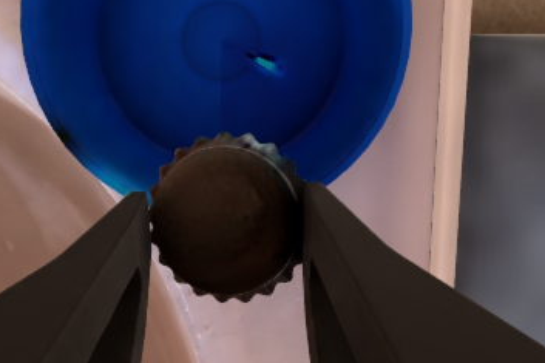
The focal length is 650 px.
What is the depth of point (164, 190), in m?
0.121
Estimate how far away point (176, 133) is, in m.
0.220
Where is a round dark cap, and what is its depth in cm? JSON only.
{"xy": [218, 217], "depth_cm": 11.9}
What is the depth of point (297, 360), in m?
0.238
